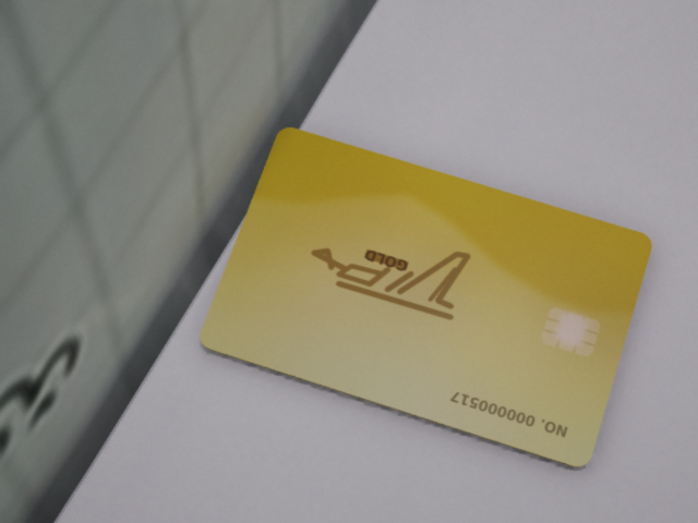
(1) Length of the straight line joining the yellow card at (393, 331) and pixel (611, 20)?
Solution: 9.2 cm
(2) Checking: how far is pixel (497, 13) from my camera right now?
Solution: 36.3 cm
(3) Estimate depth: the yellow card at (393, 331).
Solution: 33.4 cm
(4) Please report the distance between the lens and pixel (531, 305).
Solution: 33.5 cm
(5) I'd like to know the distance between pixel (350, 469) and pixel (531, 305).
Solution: 5.2 cm
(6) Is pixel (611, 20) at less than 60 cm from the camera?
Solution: yes
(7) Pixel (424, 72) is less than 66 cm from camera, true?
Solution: yes
